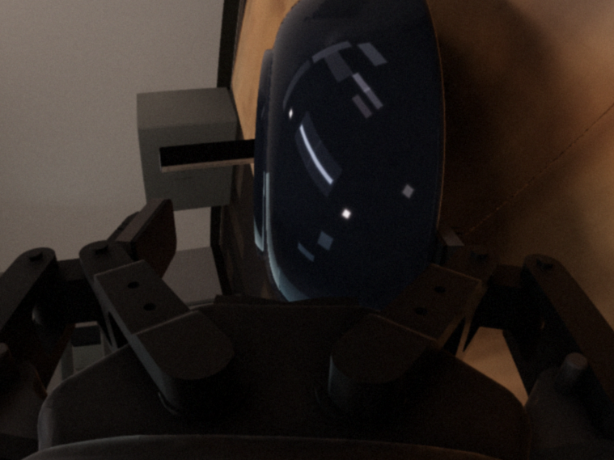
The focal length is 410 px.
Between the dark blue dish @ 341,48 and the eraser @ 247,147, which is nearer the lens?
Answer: dark blue dish
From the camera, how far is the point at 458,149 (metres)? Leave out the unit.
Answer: 0.193
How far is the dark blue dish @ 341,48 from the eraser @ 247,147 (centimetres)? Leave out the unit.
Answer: 37.4
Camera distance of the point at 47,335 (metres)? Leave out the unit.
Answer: 0.093
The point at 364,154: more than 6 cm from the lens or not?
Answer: yep
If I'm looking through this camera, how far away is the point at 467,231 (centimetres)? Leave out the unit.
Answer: 19.5
